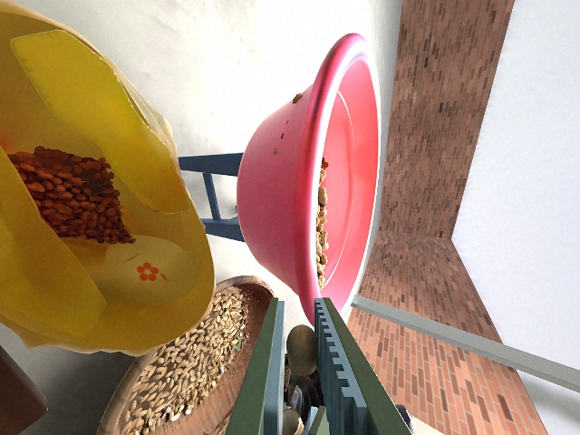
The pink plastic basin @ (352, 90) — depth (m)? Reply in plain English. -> The estimated depth of the pink plastic basin @ (352, 90) from the camera is 0.280 m.
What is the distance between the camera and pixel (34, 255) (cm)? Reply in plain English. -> The camera sees pixel (34, 255) at a depth of 14.2 cm.
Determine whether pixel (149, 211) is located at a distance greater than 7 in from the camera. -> Yes
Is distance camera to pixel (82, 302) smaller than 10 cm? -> No
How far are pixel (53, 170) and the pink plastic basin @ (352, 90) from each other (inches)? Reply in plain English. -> As the crow flies, pixel (53, 170) to the pink plastic basin @ (352, 90) is 18.6 in.
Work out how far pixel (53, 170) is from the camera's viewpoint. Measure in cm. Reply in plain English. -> From the viewpoint of this photo, pixel (53, 170) is 25.5 cm away.
